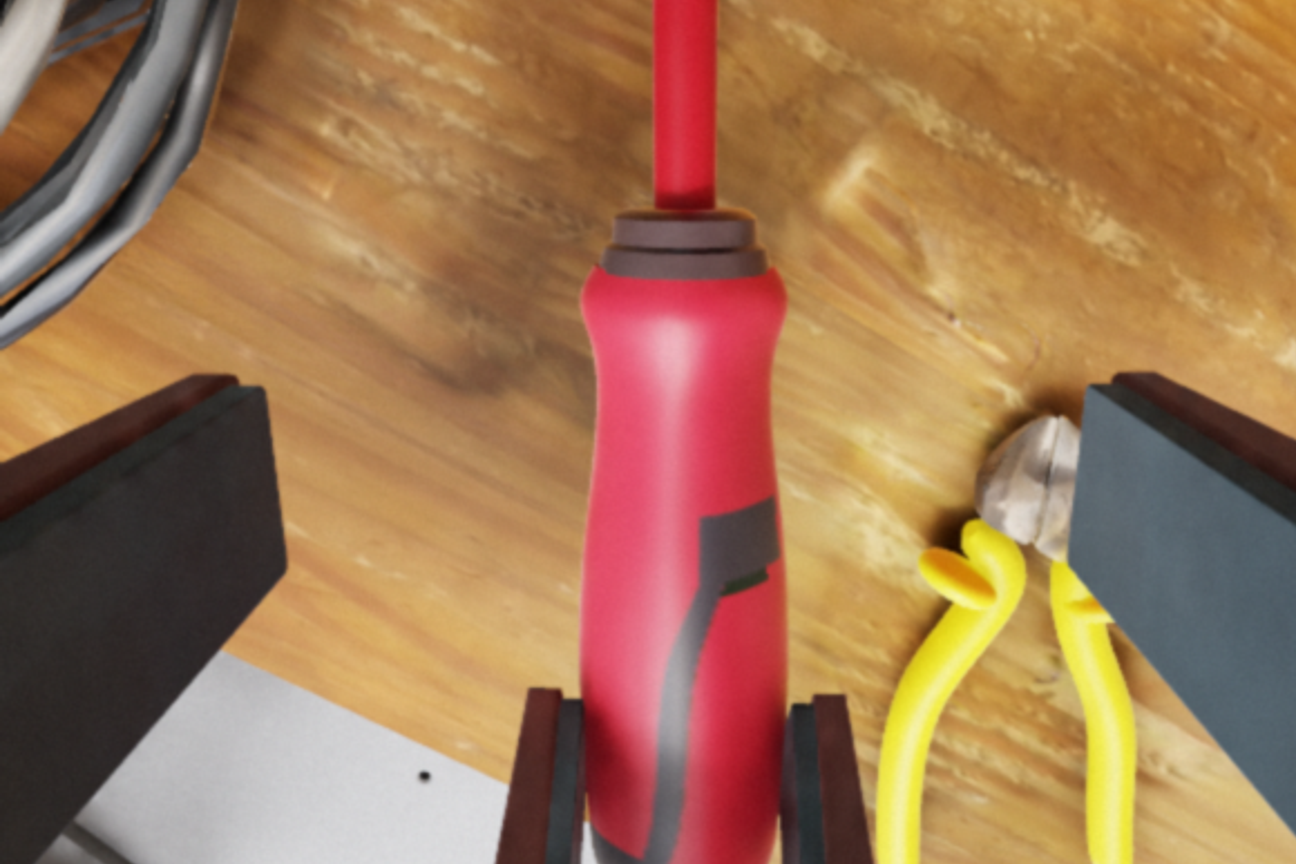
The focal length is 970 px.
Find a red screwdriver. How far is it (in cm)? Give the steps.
Position in the image: (651, 327)
Endpoints: (580, 304), (788, 304)
Apparent span = 788 - 580 = 208 px
Physical span ≈ 2.5 cm
Depth = focal length × physical span / apparent span = 970 × 2.5 / 208 = 11.7 cm
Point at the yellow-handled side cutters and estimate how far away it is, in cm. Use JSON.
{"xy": [990, 586], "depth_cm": 27.7}
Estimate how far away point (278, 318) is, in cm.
26.6
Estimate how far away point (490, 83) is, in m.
0.252
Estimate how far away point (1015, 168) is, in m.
0.263
